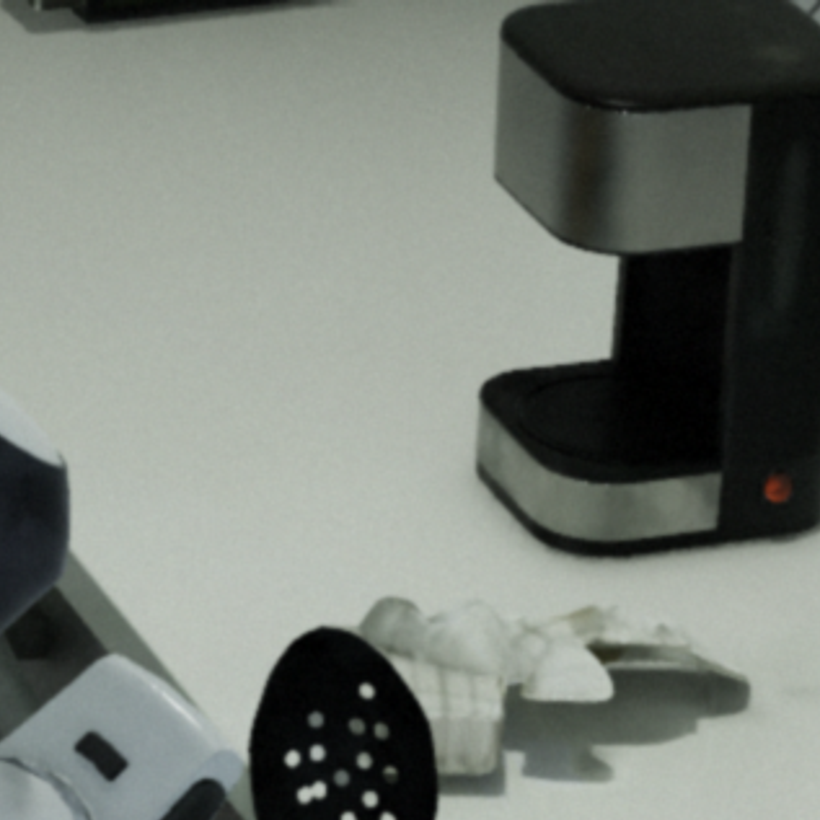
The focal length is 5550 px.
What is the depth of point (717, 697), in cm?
272.8
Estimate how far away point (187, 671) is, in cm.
271.8
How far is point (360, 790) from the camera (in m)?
2.070
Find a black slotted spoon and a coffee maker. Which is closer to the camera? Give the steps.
Black slotted spoon: pixel (332, 666), depth ≈ 204.7 cm
Coffee maker: pixel (637, 151), depth ≈ 274.0 cm
Comparison: 204.7 < 274.0
Answer: black slotted spoon
